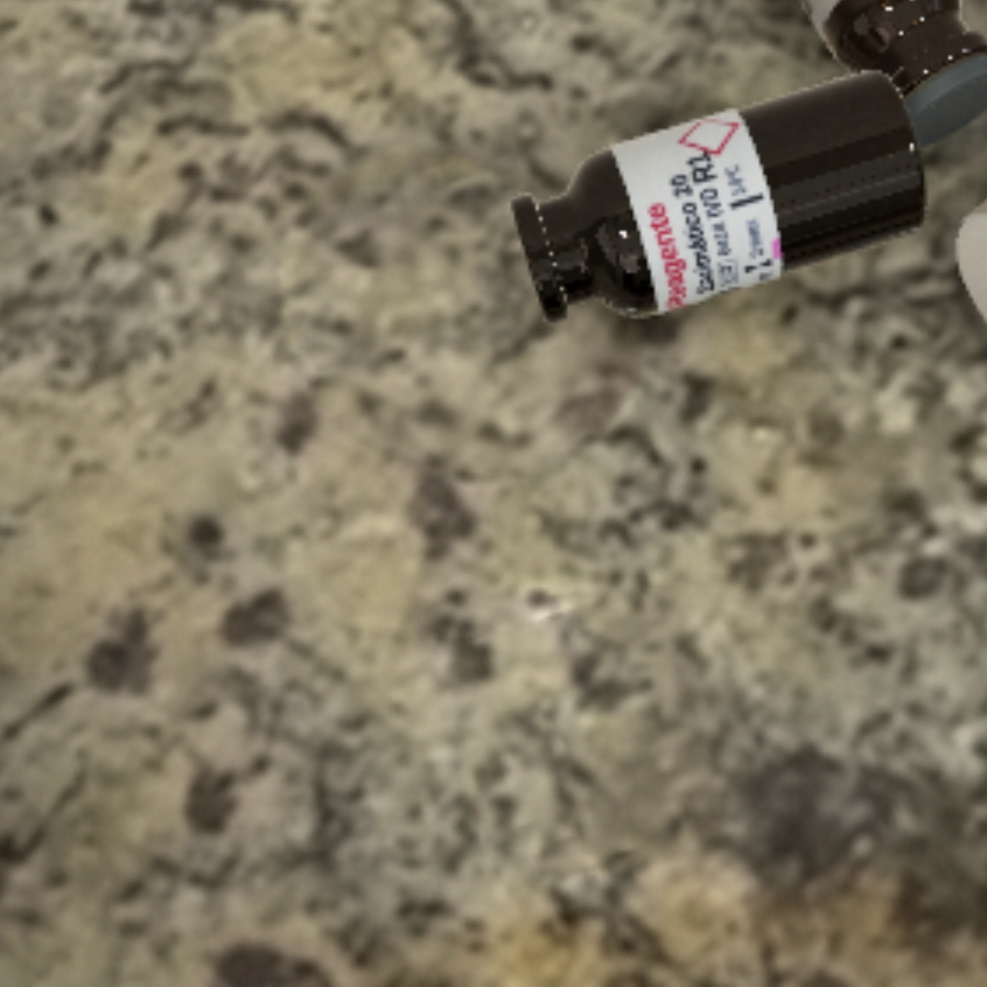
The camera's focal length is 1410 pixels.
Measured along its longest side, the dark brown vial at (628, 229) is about six centimetres.
